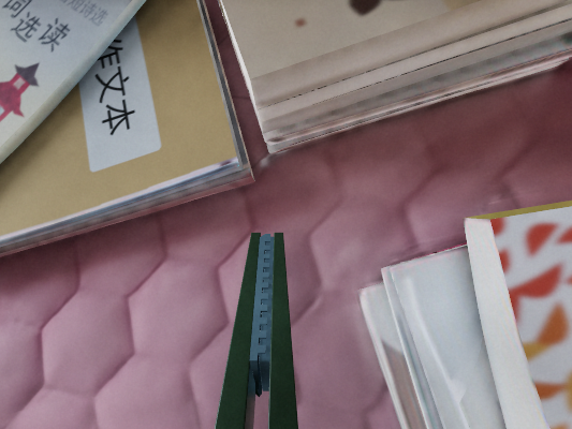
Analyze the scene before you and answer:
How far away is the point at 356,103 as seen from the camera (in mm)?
185

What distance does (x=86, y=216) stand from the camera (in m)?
0.19

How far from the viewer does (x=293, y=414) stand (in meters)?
0.06

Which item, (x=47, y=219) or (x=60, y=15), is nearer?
(x=47, y=219)

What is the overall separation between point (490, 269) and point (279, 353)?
0.414 ft

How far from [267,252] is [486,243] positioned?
0.12 metres

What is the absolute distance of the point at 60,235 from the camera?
20.6 centimetres

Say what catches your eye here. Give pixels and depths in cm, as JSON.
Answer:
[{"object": "thin book", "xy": [383, 345], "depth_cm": 17.4}, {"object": "beige book", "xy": [291, 103], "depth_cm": 15.5}, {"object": "white book", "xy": [438, 331], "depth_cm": 15.9}, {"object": "pale grey workbook", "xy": [477, 410], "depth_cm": 15.0}]

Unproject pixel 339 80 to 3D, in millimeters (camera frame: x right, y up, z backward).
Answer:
(28, 69, -149)

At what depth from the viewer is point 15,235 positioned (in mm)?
189

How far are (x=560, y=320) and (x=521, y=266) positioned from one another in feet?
0.09

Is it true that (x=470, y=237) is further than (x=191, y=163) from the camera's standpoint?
No

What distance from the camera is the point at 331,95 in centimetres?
16.1

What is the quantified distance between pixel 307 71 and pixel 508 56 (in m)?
0.14

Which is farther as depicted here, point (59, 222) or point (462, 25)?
point (59, 222)

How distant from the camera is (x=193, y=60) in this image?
7.94 inches

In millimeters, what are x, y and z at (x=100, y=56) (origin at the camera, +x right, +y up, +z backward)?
(-138, 118, -211)

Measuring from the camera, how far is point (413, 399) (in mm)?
166
